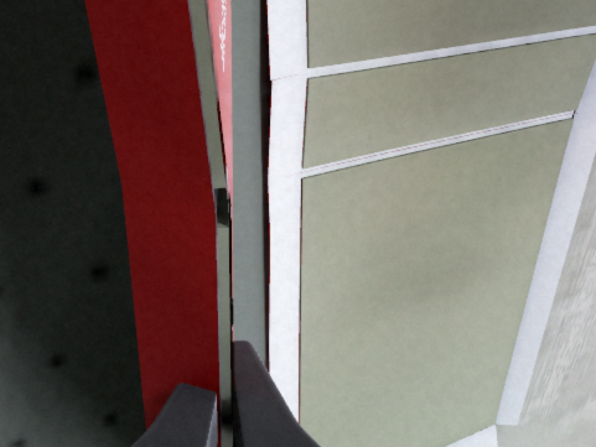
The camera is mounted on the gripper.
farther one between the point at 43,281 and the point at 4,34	The point at 43,281
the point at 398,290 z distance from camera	34 centimetres
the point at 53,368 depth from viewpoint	26 centimetres
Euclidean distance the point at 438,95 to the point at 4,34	18 centimetres
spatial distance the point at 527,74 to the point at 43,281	23 centimetres
